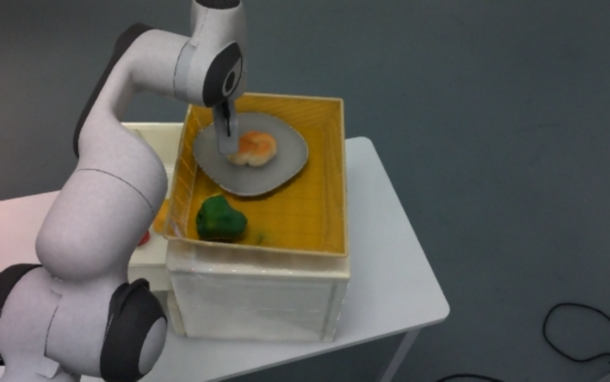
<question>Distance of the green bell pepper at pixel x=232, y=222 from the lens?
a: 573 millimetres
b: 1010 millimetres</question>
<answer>b</answer>
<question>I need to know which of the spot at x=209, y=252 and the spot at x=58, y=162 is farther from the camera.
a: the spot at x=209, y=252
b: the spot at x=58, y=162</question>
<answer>b</answer>
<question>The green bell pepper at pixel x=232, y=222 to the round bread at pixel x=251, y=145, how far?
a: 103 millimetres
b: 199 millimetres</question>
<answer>b</answer>
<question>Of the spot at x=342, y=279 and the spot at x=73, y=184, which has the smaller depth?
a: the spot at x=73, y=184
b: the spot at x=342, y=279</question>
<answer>a</answer>
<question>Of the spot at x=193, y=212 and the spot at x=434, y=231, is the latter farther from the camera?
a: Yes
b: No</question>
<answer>a</answer>
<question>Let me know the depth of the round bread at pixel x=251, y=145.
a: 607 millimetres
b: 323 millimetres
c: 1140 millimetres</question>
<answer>c</answer>
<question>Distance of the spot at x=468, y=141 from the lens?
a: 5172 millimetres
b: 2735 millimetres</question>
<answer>b</answer>
